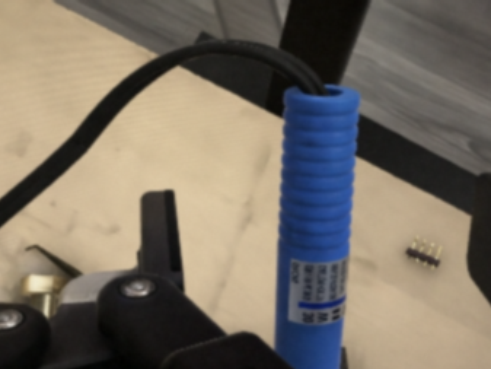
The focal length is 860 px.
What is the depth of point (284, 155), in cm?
19.5
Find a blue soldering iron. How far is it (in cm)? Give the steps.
Location: (302, 212)
Edges: (276, 242), (349, 246)
Apparent size = sqrt((349 - 276)^2 + (246 - 242)^2) = 73 px
Actual size ≈ 1.7 cm
Distance from the camera = focal length * actual size / apparent size = 860 * 1.7 / 73 = 20.0 cm
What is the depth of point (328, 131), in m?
0.186
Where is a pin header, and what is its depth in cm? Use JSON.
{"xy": [410, 251], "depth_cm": 35.3}
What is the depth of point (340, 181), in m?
0.191
